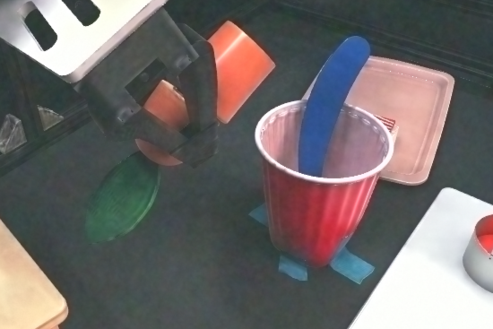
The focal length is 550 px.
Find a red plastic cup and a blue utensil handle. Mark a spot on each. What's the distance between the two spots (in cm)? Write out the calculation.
Red plastic cup: at (308, 210), depth ≈ 39.0 cm
Blue utensil handle: at (324, 115), depth ≈ 42.1 cm
Gap across the image ≈ 7.3 cm
Depth gap = 42.1 - 39.0 = 3.1 cm
Straight-line distance = √(gap across the image² + depth gap²) = √(7.3² + 3.1²) = 7.9 cm
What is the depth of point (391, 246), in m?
0.461
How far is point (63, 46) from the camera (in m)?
0.165
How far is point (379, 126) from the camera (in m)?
0.410
